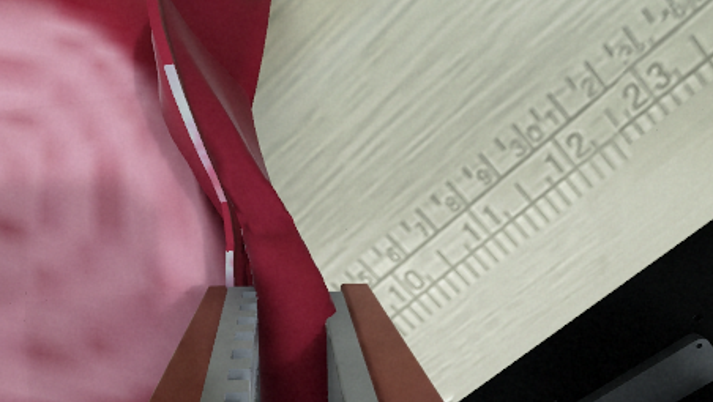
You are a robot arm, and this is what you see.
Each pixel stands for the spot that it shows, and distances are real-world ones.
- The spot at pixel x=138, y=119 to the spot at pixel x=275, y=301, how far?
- about 5.1cm
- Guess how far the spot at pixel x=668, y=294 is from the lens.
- about 65.0cm
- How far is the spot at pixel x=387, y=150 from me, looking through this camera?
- about 13.4cm
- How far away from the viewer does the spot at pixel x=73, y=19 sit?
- about 9.8cm
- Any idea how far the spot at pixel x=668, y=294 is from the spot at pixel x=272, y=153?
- about 65.6cm
